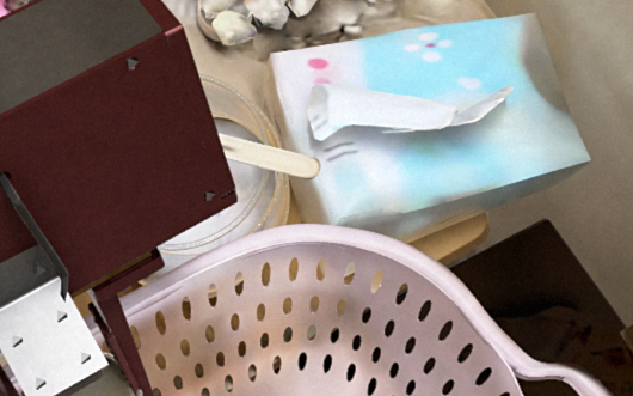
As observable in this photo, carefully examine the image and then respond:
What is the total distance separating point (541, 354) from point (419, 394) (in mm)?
109

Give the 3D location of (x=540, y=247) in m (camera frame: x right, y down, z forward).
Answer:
(0.126, 0.028, 0.746)

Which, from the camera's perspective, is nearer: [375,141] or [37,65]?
[37,65]

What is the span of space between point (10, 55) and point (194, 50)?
32.9 centimetres

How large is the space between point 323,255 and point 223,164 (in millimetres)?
157

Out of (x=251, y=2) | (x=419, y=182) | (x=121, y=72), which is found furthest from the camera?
(x=251, y=2)

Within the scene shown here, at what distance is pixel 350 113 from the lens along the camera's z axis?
0.632 m

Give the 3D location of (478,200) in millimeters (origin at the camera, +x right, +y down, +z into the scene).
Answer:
(82, 1, 670)

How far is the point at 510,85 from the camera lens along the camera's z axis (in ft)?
2.219

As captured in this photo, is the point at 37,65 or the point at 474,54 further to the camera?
the point at 474,54

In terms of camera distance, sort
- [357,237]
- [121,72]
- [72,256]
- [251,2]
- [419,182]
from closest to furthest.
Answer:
[121,72] → [72,256] → [357,237] → [419,182] → [251,2]

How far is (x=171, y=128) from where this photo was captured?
423 mm

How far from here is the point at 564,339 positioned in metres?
0.728

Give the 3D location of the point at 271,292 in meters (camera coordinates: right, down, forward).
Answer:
(-0.021, 0.044, 0.615)

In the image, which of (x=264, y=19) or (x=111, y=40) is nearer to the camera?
(x=111, y=40)

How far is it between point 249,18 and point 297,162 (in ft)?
0.473

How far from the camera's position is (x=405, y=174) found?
651mm

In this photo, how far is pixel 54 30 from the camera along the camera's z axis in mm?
408

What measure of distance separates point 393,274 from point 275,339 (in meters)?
0.086

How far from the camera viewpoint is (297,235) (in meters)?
0.584

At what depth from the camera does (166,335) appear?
602mm

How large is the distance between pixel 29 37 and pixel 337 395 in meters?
0.318

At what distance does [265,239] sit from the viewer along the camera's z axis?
0.582m
